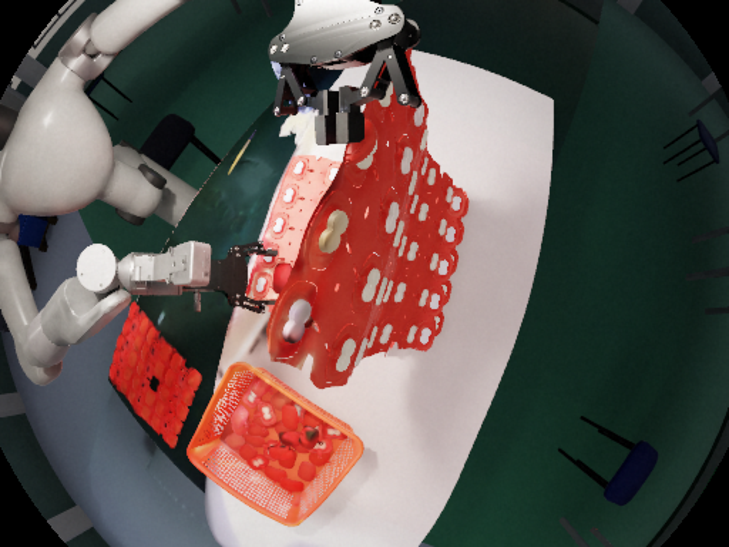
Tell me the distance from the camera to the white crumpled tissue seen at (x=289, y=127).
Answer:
57.9 cm
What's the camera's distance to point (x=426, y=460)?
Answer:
46.5 cm
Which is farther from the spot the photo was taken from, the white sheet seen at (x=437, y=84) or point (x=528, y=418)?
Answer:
point (x=528, y=418)
